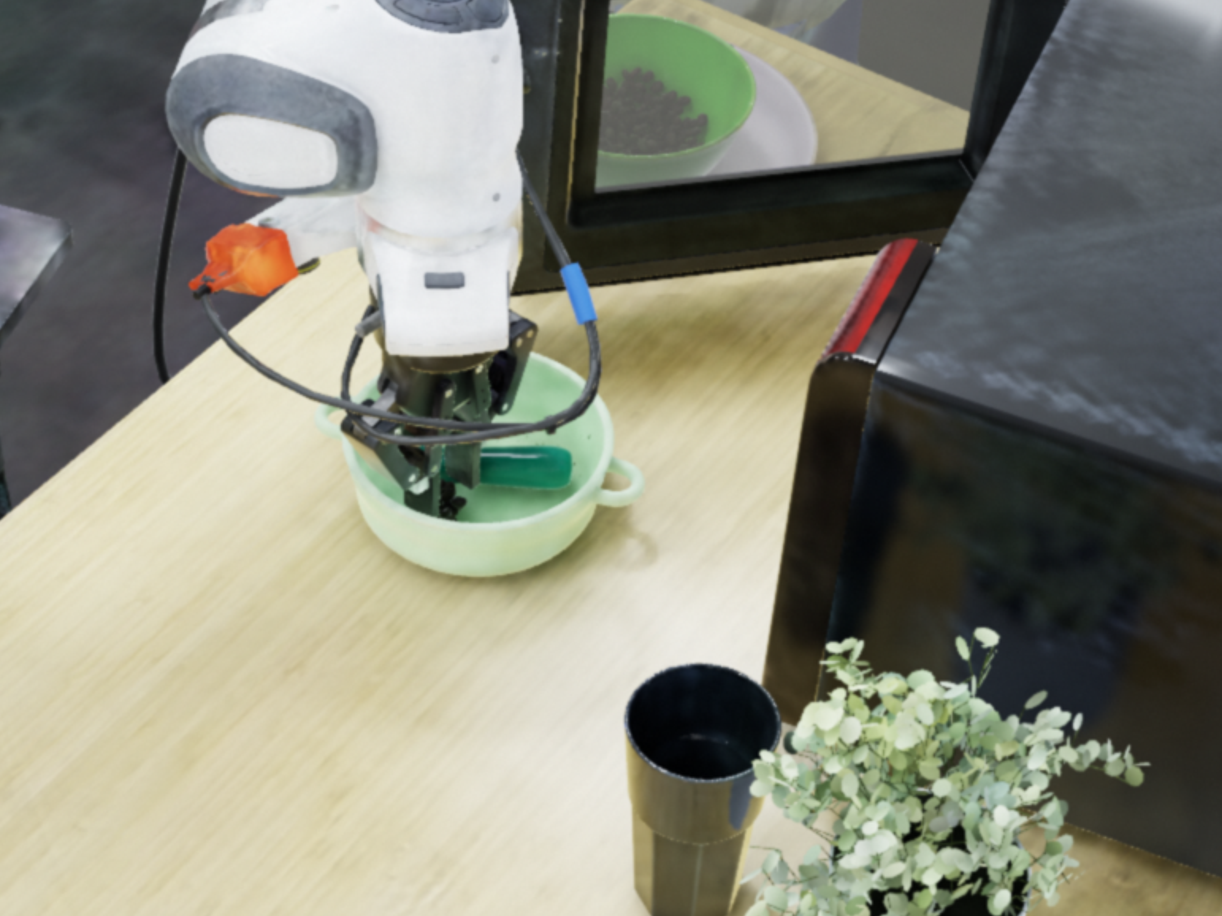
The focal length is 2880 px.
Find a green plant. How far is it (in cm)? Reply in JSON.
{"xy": [929, 881], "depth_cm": 131.2}
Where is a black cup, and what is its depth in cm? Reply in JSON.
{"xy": [704, 797], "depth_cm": 139.1}
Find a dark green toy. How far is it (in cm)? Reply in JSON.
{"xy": [500, 468], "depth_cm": 169.0}
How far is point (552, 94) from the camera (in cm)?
168.9
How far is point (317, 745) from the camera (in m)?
1.55
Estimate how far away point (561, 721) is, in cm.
157.7
